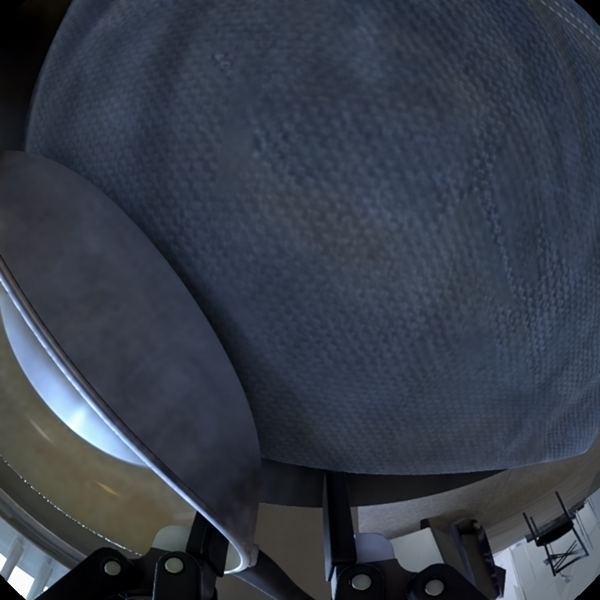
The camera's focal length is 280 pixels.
Work out how far point column 384, row 54 is from the camera's viewpoint. (in mm) Just the number.
Answer:
68
Work out how far point column 366, row 237 is from the camera's viewpoint. (in mm) Just the number.
Answer:
94
Work out how far point column 137, row 128 is from the camera's viewpoint. (in mm) Just the number.
Answer:
83
Work out how far point column 151, row 238 is from the camera's viewpoint. (in mm) Just the number.
Answer:
100
Work out how far point column 506, row 241 is from the camera's viewpoint. (in mm) Just the number.
Answer:
89
Work out how far point column 162, row 28 is from the camera's viewpoint. (in mm) Just the number.
Answer:
64
